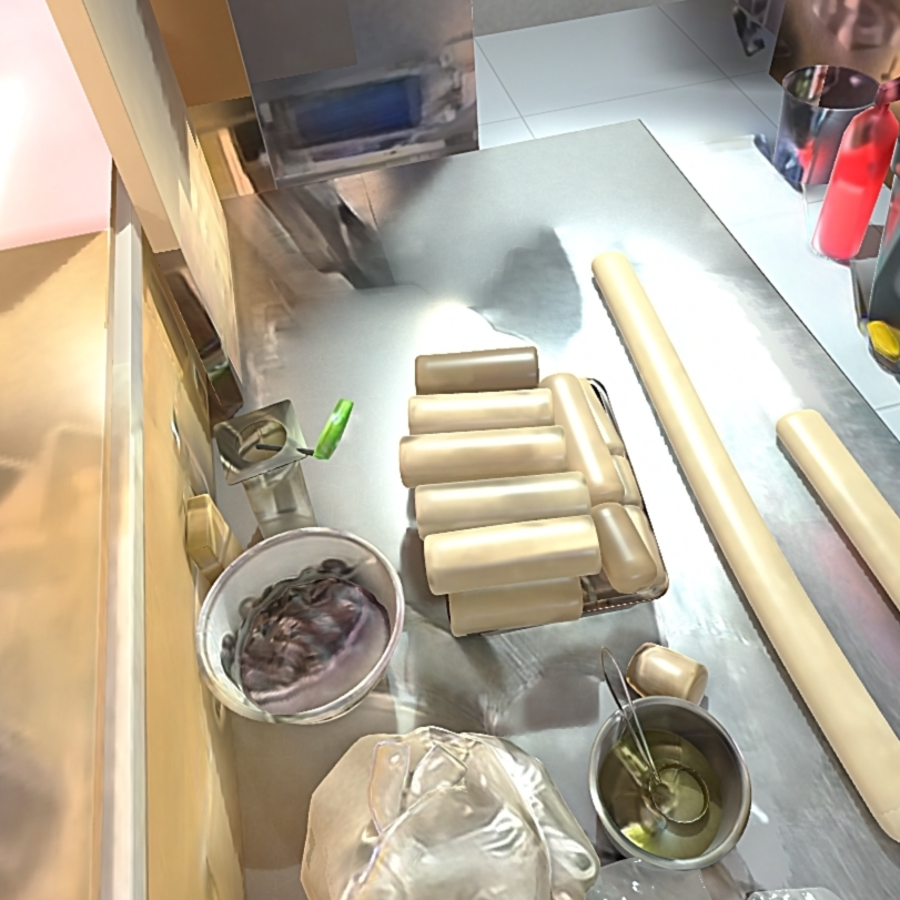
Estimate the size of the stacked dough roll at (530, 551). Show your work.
Actual size ~ 15.9 cm
Opposite edges: (425, 565), (599, 542)
Apparent size = sqrt((599 - 425)**2 + (565 - 542)**2) = 176 px
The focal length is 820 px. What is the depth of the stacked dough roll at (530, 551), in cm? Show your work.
Distance from the camera = focal length * actual size / apparent size = 820 * 15.9 / 176 = 74.1 cm
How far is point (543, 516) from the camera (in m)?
0.77
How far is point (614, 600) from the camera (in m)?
0.78
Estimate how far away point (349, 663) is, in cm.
75.6
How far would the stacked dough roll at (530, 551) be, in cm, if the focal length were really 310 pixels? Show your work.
Distance from the camera = focal length * actual size / apparent size = 310 * 15.9 / 176 = 28.0 cm
